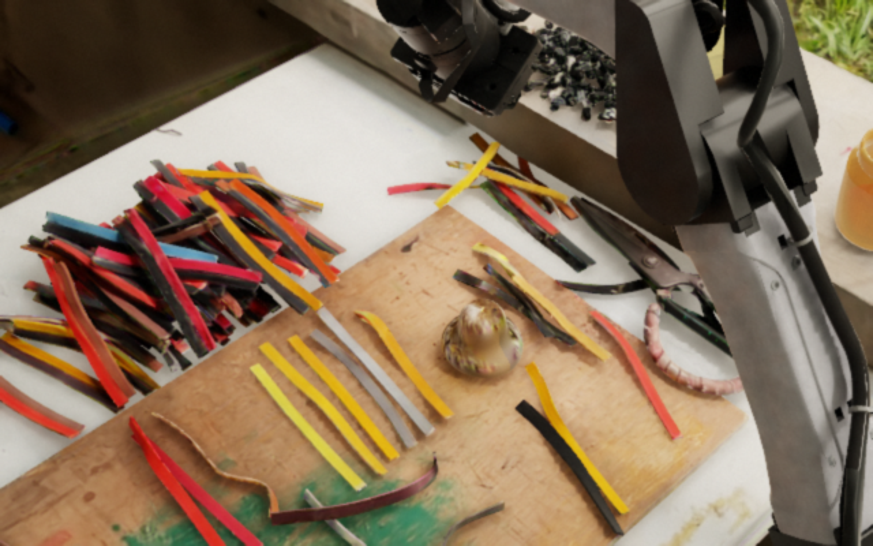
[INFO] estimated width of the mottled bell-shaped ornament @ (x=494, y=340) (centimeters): 5.8
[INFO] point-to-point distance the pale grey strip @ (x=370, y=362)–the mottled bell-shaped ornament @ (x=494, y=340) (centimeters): 9.7
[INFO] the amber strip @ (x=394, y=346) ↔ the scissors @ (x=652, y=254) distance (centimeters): 23.5
